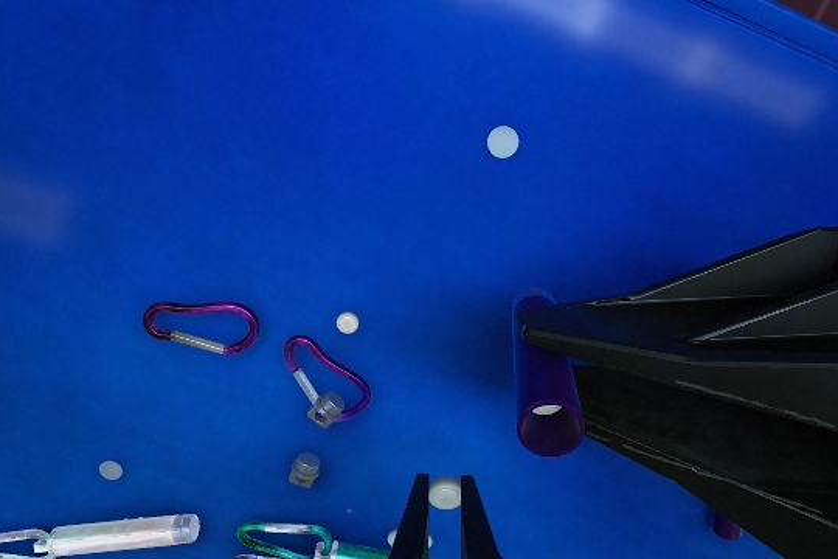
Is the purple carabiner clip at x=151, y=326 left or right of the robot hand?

Left

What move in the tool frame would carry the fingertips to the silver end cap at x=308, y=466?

6.0 cm to the left, 5.1 cm down and 9.6 cm forward

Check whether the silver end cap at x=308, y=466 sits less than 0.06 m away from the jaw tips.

No

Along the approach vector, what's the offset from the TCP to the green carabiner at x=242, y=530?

About 10.4 cm

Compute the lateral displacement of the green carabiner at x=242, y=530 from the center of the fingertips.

9.5 cm to the left

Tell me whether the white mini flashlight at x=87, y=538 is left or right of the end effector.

Left

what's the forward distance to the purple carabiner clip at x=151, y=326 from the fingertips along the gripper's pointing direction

About 9.9 cm

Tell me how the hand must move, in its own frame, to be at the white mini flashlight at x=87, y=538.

16.2 cm to the left, 8.7 cm down and 9.3 cm forward

